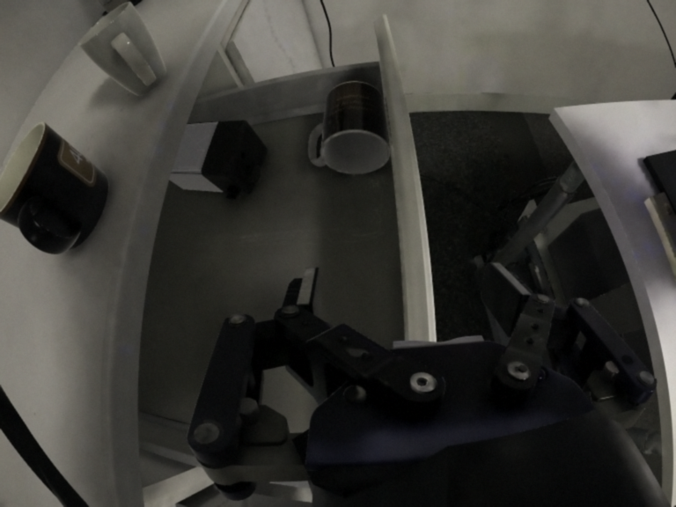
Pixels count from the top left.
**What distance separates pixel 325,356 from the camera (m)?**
0.086 m

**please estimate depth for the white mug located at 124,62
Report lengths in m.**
0.228 m

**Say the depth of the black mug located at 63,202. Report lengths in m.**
0.185 m

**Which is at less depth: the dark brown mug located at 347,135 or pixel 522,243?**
The dark brown mug located at 347,135

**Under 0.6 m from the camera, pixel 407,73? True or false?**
False

